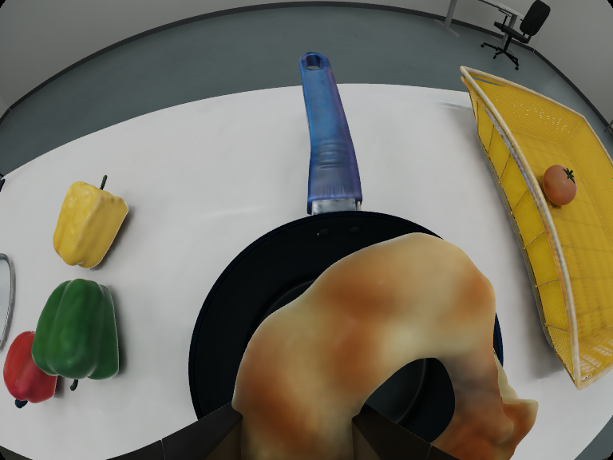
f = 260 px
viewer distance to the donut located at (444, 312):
53 mm
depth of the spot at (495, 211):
252 mm
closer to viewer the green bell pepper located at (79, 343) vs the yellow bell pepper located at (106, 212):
the green bell pepper
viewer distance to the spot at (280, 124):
309 mm
